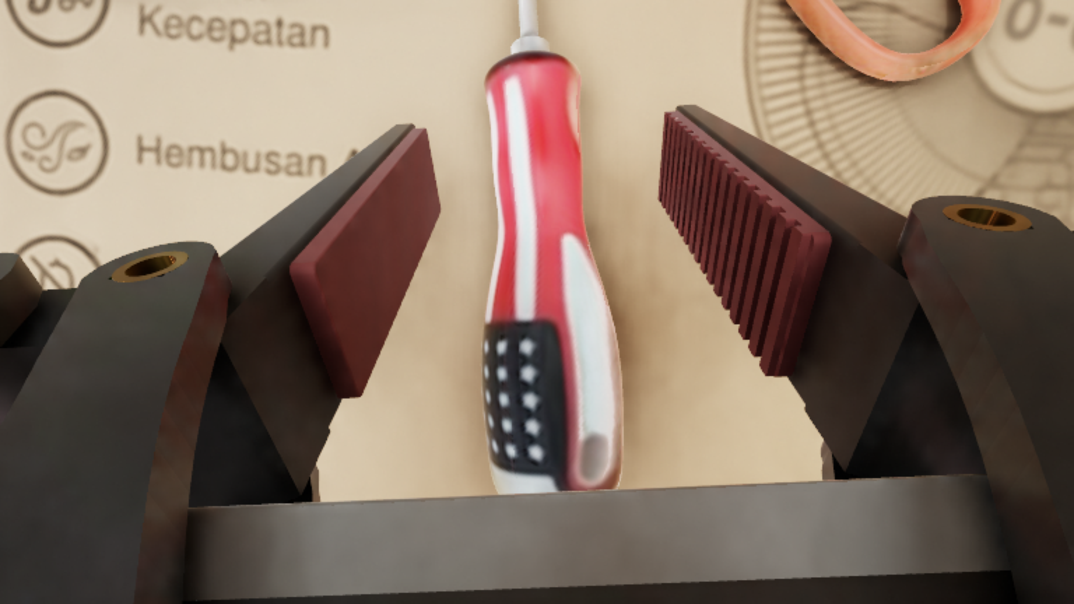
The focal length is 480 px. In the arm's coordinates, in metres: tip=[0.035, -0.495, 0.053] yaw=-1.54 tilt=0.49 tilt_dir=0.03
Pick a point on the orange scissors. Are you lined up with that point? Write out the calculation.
Orange scissors: at (835, 28)
Going straight down, the gripper lands at: (546, 173)
Error right in the image ≈ 0.091 m
Error up in the image ≈ 0.042 m
Image right, in the arm's axes = (cos(yaw), sin(yaw)) = (cos(-1.54), sin(-1.54)) = (0.031, -1.000)
Image up, in the arm's axes = (-sin(yaw), cos(yaw)) = (1.000, 0.031)
Move = error right × image right + error up × image up = 0.091 × (0.031, -1.000) + 0.042 × (1.000, 0.031) = (0.045, -0.090) m
New position = tip + move = (0.035, -0.495) + (0.045, -0.090) = (0.080, -0.585) m
Distance to move = √(0.045² + (-0.090)²) = 0.101 m
Lined up (within 0.02 m)? 0.101 ≥ 0.02, so no
